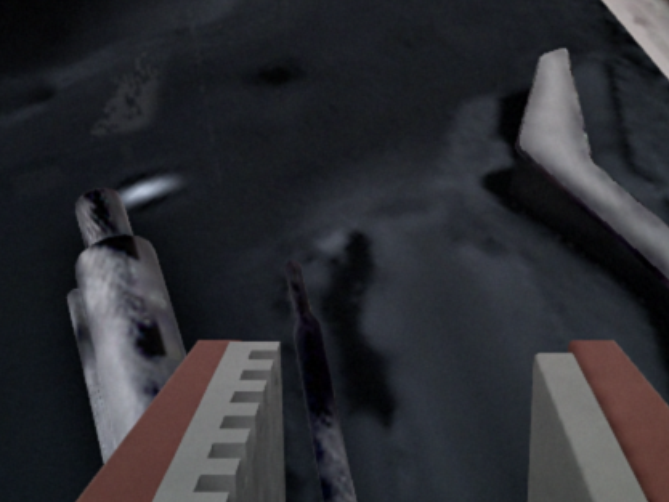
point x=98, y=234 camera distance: 12.0 centimetres
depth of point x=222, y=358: 7.2 centimetres
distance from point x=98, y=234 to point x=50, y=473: 2.9 centimetres
